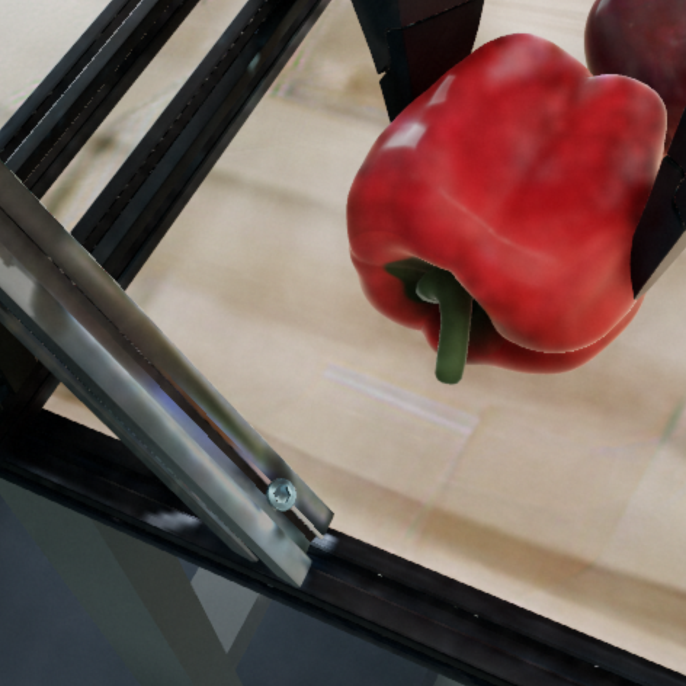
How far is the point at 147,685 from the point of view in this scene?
960mm

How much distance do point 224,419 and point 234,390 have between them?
5.8 cm

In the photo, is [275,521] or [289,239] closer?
[275,521]

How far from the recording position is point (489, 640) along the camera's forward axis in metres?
0.324

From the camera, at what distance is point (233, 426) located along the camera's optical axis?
318 millimetres

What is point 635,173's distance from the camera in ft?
0.896

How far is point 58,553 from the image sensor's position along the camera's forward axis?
2.412 feet

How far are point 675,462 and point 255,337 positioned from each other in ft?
0.461

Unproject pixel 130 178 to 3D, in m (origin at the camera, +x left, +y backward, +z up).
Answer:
(0.076, -0.406, 0.059)

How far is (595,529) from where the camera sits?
33.4cm

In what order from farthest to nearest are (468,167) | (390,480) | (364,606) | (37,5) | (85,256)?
(37,5), (390,480), (364,606), (85,256), (468,167)

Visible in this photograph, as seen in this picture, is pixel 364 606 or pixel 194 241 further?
pixel 194 241

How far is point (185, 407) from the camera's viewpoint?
316mm

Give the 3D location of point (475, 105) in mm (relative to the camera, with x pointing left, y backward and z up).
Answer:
(-32, -273, 57)

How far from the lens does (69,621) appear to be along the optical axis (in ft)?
4.010
